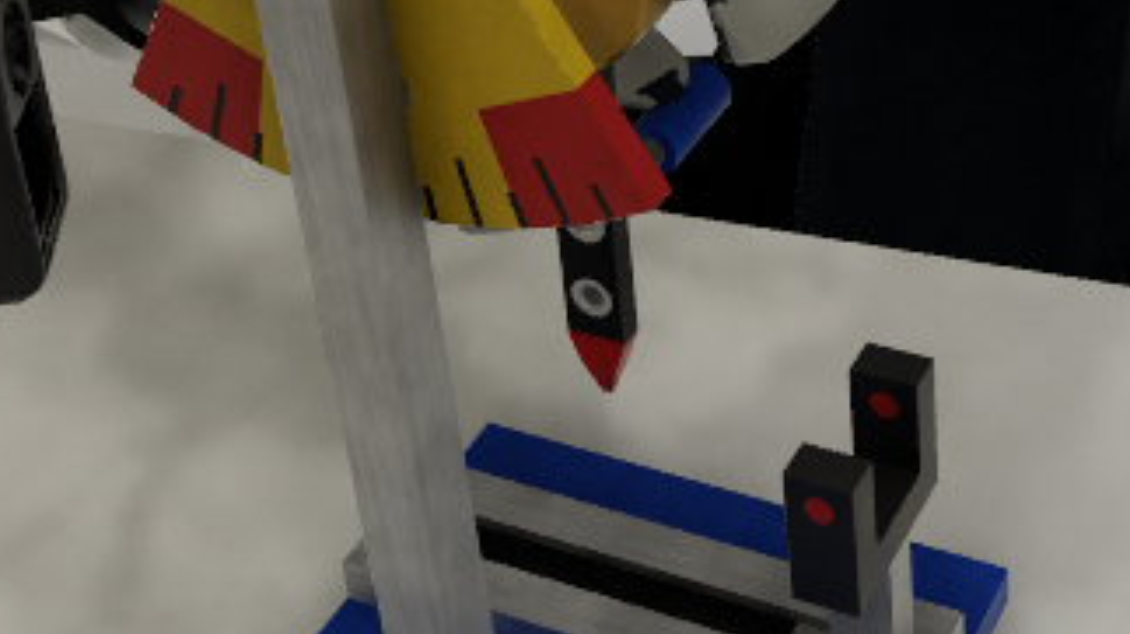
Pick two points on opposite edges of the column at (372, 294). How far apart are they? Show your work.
True span ≈ 1.8 cm
Endpoints: (318, 305), (433, 282)
Span in pixels = √((433 - 318)² + (305 - 282)²) = 117 px
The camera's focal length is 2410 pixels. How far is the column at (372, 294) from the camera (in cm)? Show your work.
Depth = focal length × true span / span in pixels = 2410 × 1.8 / 117 = 37.1 cm
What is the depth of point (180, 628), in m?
0.54
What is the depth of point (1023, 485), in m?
0.56
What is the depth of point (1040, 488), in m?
0.55
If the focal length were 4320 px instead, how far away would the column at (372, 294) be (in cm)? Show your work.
Depth = focal length × true span / span in pixels = 4320 × 1.8 / 117 = 66.5 cm
